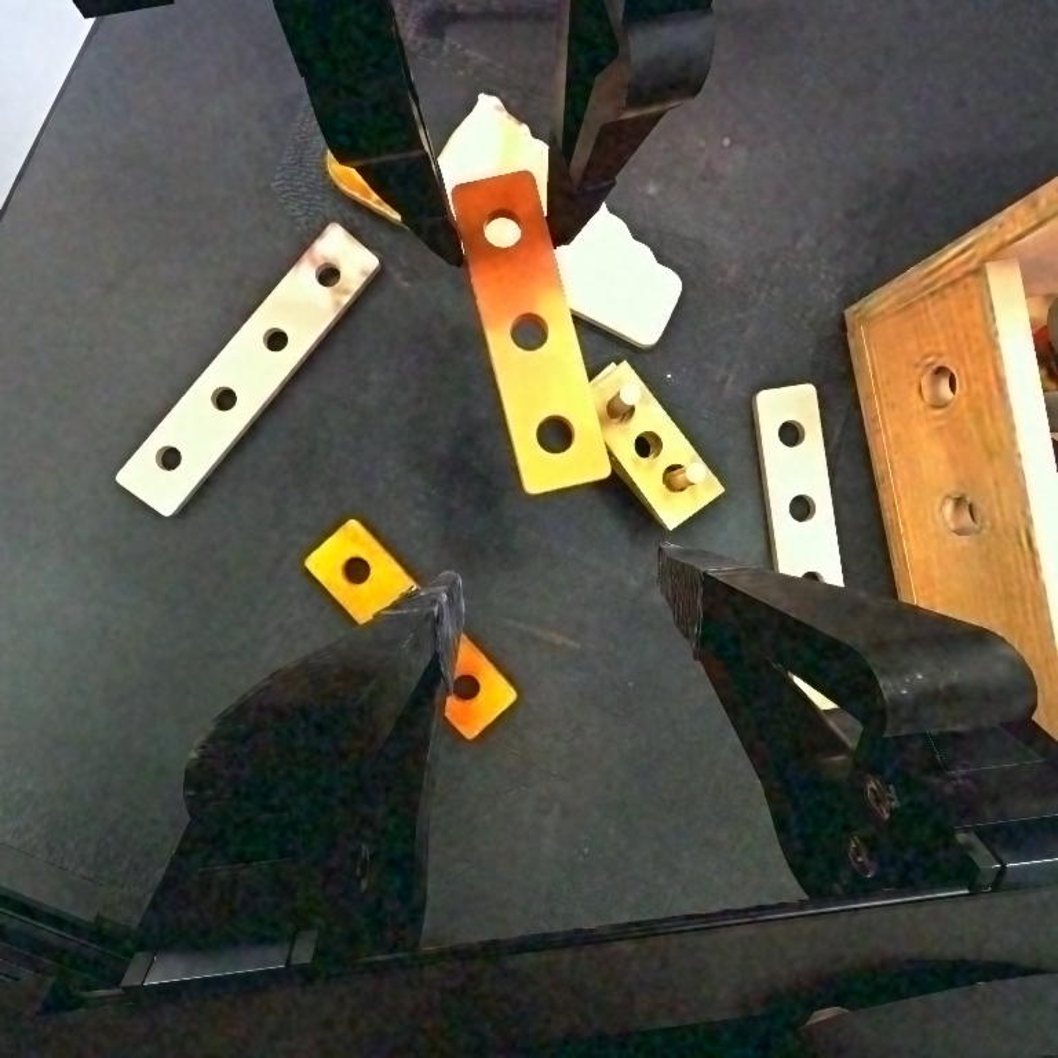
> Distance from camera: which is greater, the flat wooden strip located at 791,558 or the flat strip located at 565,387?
The flat wooden strip
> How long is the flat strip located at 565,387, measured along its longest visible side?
4 inches
